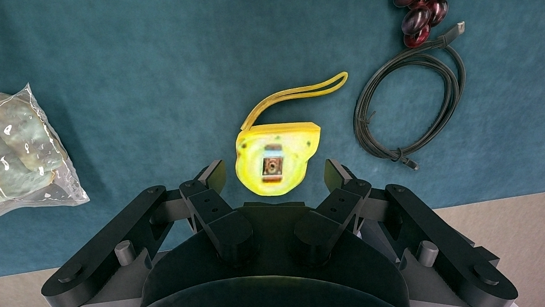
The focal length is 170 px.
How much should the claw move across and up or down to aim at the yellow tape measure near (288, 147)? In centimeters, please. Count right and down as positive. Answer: (1.2, -1.7)
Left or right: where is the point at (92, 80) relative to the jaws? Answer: left
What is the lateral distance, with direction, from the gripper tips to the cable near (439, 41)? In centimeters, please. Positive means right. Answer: 14.5
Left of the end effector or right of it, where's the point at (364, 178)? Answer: right
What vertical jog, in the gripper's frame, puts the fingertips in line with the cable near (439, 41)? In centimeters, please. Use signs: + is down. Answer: -10.4
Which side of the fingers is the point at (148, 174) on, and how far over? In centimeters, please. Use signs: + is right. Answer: -13.4
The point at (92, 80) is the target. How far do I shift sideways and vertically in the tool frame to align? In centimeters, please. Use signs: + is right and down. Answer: (-15.7, -7.1)
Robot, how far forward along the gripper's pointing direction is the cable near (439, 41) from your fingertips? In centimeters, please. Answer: 4.0
